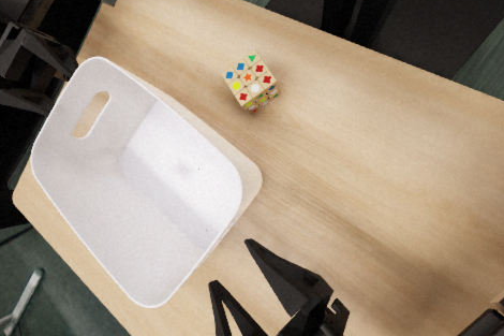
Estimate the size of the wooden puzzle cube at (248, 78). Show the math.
True size ≈ 7.4 cm
Opposite edges: (237, 62), (266, 103)
Apparent size = √((266 - 237)² + (103 - 62)²) = 50 px
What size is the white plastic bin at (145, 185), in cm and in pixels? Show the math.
True size ≈ 29.7 cm
Opposite edges: (49, 115), (214, 248)
Apparent size = √((214 - 49)² + (248 - 115)²) = 212 px
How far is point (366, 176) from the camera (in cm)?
30.6
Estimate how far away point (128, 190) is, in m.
0.388
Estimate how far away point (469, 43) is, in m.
0.622
